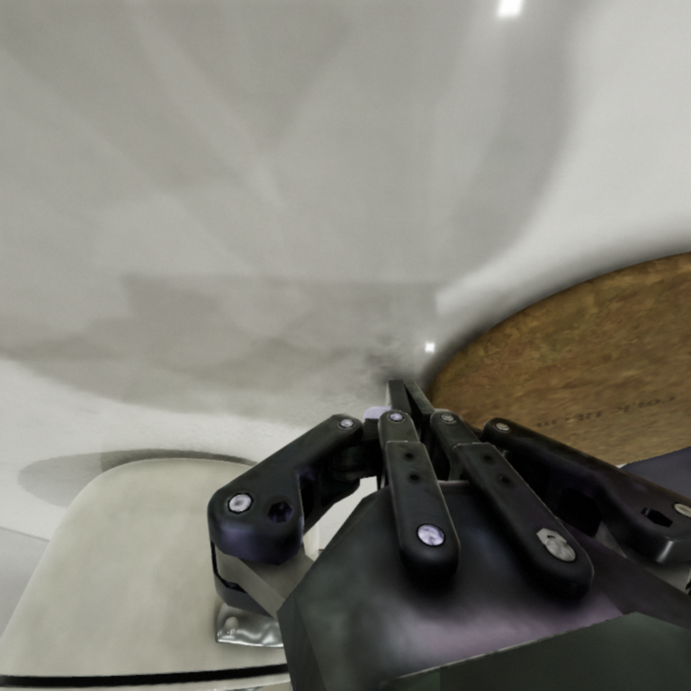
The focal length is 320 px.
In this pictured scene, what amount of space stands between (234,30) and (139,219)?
0.189ft

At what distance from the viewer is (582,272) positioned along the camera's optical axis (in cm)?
11.7

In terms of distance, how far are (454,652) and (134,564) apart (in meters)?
0.195

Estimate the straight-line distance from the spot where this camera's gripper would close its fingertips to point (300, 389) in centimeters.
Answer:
5.2

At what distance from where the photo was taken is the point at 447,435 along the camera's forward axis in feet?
0.367

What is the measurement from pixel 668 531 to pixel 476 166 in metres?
0.102

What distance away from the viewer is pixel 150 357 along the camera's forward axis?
5.90 inches

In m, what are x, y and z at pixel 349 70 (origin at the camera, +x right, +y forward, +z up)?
(0.001, 0.074, 0.063)

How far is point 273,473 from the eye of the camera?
0.294 feet

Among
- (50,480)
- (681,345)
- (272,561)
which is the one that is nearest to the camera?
(272,561)

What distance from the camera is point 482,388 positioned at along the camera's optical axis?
152mm

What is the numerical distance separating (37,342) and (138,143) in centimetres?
11.1

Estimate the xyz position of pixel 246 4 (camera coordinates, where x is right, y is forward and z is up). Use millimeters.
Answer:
(-20, 66, 69)

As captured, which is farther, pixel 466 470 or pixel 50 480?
pixel 50 480

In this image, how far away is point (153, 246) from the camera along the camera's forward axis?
106 millimetres

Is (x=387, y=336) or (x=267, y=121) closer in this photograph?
(x=267, y=121)

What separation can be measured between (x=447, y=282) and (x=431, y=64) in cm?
6.4

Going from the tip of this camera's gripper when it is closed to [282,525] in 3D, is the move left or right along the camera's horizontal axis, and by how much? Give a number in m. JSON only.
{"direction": "left", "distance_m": 0.042}

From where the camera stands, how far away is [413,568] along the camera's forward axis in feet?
0.211

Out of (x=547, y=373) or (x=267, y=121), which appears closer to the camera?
(x=267, y=121)

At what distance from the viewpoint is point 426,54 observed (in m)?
0.072

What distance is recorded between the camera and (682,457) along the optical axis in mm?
685

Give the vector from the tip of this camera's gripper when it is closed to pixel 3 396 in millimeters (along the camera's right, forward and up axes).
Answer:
(-210, 4, 0)

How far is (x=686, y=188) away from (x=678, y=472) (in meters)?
1.010

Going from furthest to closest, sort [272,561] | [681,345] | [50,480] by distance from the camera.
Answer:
[50,480], [681,345], [272,561]

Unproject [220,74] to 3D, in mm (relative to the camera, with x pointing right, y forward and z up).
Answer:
(-28, 74, 62)

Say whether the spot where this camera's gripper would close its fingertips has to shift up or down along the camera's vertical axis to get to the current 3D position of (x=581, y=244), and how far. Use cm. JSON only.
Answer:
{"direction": "up", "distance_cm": 6.0}
